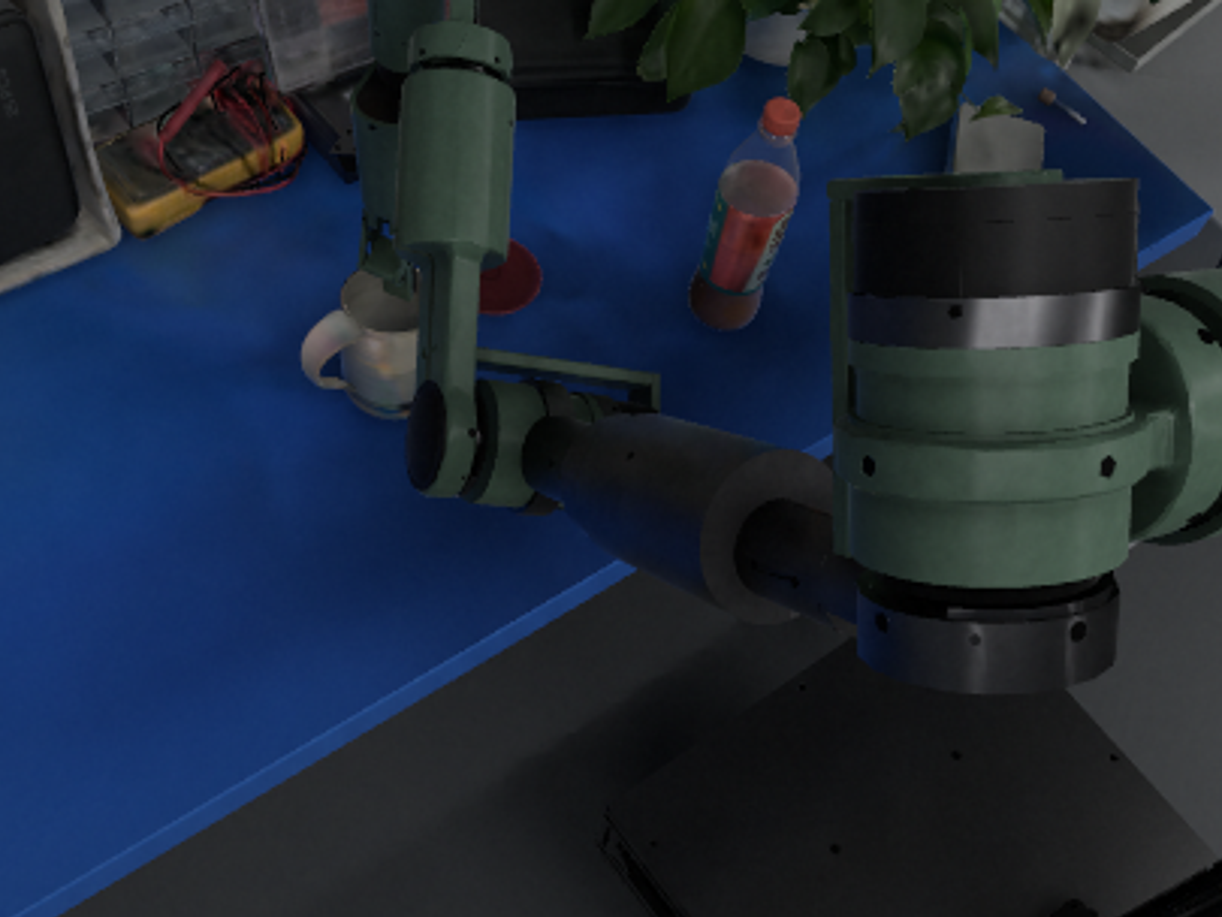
**Question:** need width of the clear plastic bottle near (x=764, y=188)
Give it in millimetres. Reply in plain English.
**Answer:** Around 62 millimeters across.

**Question:** Estimate the camera's range to the yellow multimeter near (x=203, y=161). Give it in millimetres. Reply in plain English.
**Answer:** Its depth is about 1132 millimeters.

